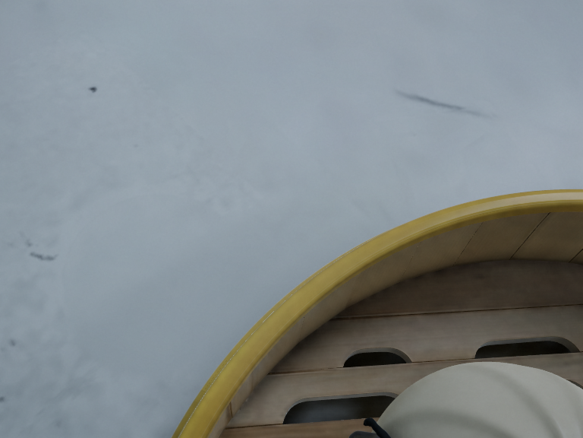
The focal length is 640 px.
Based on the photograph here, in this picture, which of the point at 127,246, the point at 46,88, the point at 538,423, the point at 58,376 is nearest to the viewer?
the point at 538,423

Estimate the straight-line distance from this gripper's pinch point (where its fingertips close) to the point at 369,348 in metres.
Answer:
0.070

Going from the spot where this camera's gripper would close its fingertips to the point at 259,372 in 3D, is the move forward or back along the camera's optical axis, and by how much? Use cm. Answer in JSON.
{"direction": "forward", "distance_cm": 5.1}

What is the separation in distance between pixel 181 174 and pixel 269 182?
3.2cm

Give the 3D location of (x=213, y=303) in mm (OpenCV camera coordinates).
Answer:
(-26, 28, 215)

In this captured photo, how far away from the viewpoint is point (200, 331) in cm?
21.0

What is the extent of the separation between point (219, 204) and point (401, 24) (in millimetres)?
116

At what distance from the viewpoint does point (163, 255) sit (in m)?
0.222

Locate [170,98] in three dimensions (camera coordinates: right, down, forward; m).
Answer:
(-0.047, -0.047, 0.253)

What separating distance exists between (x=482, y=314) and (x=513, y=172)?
0.078m

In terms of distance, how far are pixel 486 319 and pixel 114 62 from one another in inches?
6.83

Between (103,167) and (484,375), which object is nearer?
(484,375)

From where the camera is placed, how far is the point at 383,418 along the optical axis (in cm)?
11.4

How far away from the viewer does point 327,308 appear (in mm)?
172

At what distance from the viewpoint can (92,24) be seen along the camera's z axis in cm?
26.8

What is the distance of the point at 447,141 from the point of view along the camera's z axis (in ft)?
0.820

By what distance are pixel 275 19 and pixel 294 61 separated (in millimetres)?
24

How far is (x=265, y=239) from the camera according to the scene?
227mm

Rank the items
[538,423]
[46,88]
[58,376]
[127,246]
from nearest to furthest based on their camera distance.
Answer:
[538,423] < [58,376] < [127,246] < [46,88]

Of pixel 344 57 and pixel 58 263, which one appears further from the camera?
pixel 344 57

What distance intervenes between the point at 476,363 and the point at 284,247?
0.387 ft

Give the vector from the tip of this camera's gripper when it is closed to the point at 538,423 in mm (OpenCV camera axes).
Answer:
(-1, -16, -18)

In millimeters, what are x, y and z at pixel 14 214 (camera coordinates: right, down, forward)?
(-97, -2, 226)

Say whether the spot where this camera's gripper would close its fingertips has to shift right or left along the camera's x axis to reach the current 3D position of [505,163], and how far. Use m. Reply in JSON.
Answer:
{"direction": "right", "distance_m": 0.044}

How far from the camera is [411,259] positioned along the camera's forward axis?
0.177 m

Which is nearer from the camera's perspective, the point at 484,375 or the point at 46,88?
the point at 484,375

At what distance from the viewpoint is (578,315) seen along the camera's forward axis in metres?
0.189
